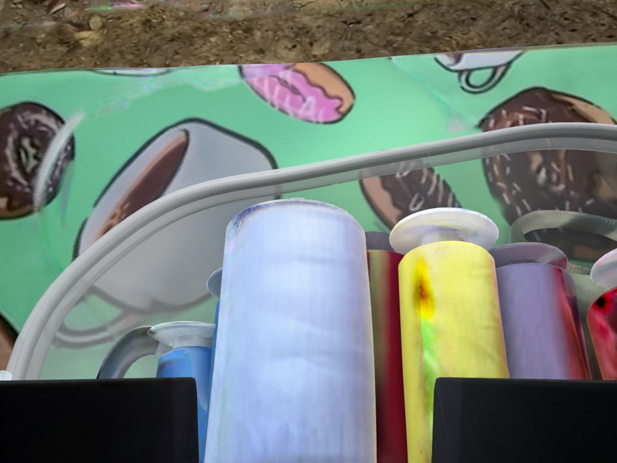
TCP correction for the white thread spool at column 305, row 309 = 0.1 cm left and 0.9 cm up.
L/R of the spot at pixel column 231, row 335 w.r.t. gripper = Left.
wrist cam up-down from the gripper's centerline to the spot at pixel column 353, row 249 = 1.7 cm up.
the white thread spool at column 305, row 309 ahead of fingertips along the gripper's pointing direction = 2.5 cm.
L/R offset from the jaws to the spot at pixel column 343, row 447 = 0.5 cm right.
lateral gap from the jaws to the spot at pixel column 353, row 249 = 0.8 cm right.
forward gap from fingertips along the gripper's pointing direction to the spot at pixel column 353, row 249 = 3.8 cm.
